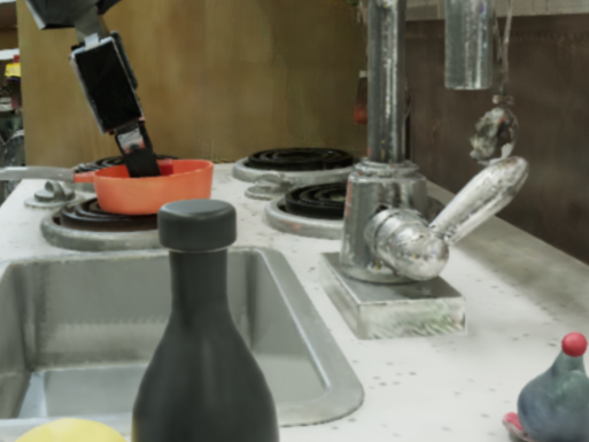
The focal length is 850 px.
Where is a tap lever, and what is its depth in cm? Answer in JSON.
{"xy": [418, 258], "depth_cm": 37.6}
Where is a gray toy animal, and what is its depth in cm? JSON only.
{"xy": [553, 410], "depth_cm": 26.0}
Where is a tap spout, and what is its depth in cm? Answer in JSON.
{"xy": [385, 63], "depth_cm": 41.5}
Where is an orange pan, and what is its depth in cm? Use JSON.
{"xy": [121, 200], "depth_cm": 57.7}
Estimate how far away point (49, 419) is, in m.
0.317
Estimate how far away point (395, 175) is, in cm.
41.4
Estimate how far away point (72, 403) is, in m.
0.491
